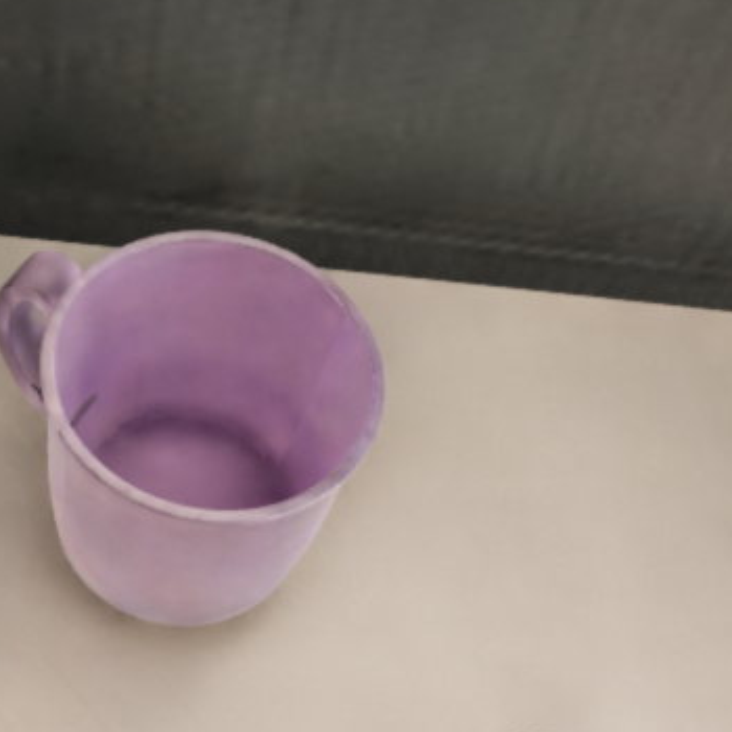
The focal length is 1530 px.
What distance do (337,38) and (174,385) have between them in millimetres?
98

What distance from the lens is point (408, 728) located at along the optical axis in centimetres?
25.6

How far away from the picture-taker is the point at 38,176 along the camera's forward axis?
36.8cm

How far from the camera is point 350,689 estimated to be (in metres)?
0.257

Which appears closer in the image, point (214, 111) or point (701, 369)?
point (701, 369)

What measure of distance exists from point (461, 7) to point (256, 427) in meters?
0.106

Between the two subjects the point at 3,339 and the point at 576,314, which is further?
the point at 576,314

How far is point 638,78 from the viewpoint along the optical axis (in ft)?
1.117

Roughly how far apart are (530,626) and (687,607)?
0.030 metres

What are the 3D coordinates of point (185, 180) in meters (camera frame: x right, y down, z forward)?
(-0.044, -0.045, 0.370)

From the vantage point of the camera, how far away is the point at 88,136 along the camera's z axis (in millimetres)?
355

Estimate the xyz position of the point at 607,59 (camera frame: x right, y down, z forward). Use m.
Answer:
(0.053, -0.067, 0.335)

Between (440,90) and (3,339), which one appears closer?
(3,339)

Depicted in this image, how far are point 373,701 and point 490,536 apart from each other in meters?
0.039

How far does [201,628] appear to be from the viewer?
25.8 centimetres

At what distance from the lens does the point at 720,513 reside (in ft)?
0.960

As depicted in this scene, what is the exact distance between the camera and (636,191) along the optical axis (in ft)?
1.236

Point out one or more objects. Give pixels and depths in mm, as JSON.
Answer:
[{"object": "purple cup", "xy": [159, 419], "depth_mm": 274}]
